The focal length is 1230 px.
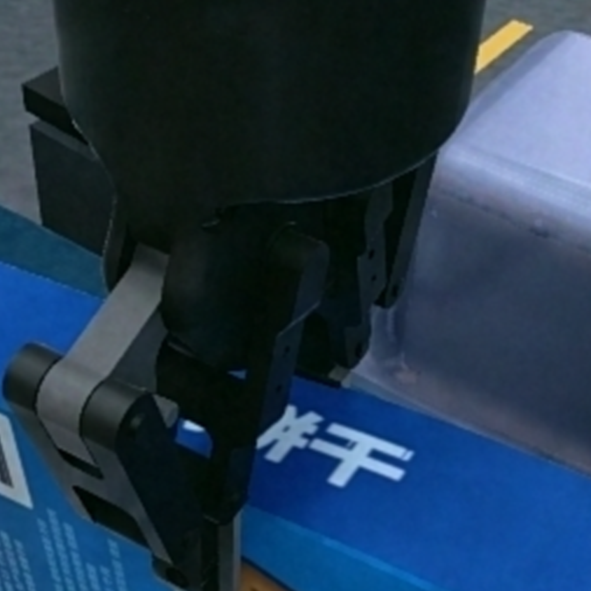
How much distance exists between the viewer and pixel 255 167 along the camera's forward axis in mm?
197

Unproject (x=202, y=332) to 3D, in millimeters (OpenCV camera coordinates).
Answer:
(-17, 7, 221)

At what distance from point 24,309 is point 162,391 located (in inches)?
3.54

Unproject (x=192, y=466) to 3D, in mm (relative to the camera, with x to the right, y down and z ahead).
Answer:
(-22, 36, 258)

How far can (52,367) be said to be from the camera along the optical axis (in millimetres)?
207

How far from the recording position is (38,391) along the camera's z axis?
20.7 centimetres

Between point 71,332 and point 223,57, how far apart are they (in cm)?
15.0

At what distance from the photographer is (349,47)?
186 millimetres

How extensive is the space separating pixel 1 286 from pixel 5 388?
0.436 ft

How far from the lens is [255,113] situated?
0.626 feet

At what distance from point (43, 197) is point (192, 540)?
622 millimetres

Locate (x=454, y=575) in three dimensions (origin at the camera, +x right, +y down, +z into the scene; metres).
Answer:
(0.033, 0.058, 0.253)

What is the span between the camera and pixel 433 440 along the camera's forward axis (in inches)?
11.16

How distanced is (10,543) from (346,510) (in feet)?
0.385

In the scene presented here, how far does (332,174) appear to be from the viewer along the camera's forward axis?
200mm

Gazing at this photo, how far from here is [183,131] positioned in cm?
19.6

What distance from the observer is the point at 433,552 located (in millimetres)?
257
